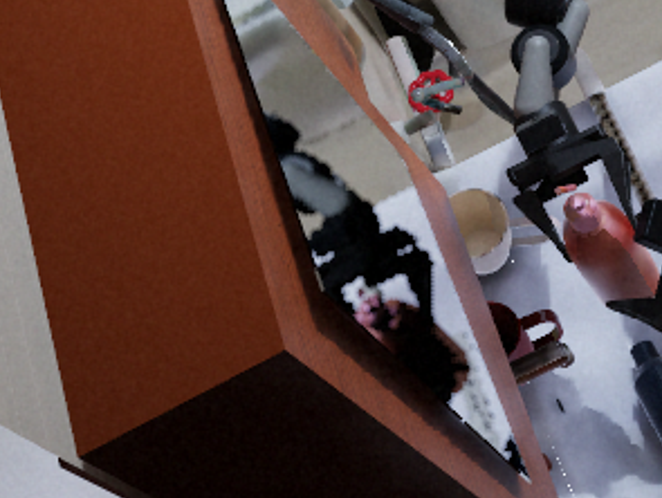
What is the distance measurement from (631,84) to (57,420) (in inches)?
43.47

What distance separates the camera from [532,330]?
1.865m

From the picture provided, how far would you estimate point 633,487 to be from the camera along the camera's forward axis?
179.2cm

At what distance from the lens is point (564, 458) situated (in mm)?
1765

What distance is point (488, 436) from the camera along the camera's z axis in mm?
1221

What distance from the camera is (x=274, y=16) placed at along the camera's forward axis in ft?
3.999

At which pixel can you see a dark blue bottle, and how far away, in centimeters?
(660, 384), 181.8 centimeters

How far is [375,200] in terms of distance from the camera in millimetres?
1248

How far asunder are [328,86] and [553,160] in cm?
37.4

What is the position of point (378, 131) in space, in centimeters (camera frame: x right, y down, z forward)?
(4.0, -9.9, 140.7)

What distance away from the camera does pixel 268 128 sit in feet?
3.377

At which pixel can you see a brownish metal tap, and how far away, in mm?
(532, 362), 1701 mm

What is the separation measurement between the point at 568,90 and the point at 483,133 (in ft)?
0.537

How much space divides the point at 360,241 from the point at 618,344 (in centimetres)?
85.4

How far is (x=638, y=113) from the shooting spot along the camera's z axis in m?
1.877

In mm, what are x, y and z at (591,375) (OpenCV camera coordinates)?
(290, 141, 1876)
